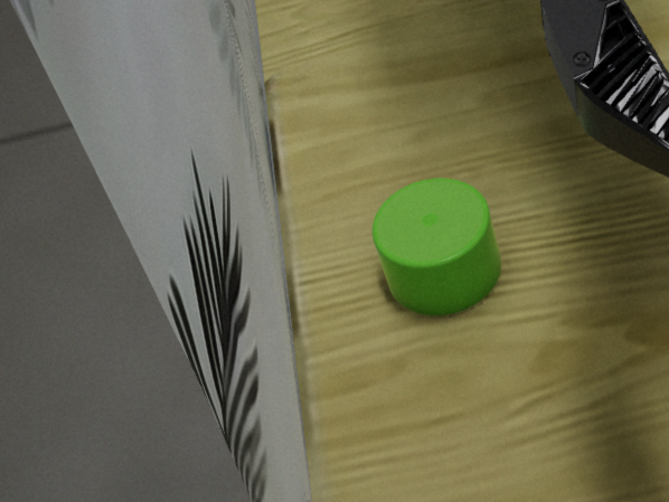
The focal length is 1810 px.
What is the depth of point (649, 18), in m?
0.945
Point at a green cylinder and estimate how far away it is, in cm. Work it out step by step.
Location: (460, 263)
Endpoints: (417, 182), (460, 311)
Apparent size = √((460 - 417)² + (311 - 182)²) = 136 px
Real size ≈ 6.3 cm
Depth = focal length · real size / apparent size = 1810 · 6.3 / 136 = 83.8 cm
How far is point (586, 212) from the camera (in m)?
0.856
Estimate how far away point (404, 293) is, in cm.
82.2
